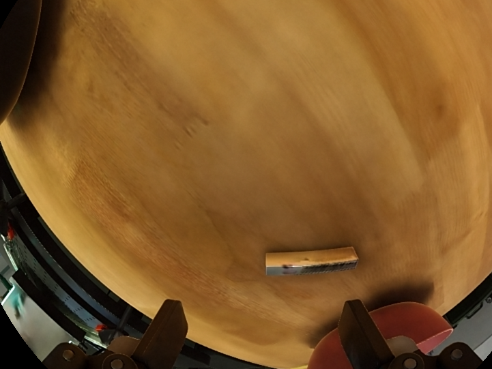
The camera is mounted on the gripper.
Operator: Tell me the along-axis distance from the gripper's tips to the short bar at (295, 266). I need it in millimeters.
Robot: 26 mm
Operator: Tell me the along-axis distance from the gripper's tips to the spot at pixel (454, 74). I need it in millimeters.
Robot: 6 mm
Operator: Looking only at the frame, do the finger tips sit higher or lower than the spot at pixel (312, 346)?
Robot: higher
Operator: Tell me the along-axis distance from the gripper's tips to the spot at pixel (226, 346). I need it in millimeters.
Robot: 90 mm
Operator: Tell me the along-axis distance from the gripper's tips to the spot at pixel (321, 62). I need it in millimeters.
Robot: 10 mm
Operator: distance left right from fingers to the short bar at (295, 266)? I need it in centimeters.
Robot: 1.9 cm right
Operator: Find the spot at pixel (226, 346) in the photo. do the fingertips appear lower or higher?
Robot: higher
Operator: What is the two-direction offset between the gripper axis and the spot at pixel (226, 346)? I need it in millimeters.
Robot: 47 mm left, 174 mm down
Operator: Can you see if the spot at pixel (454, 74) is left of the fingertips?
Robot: no
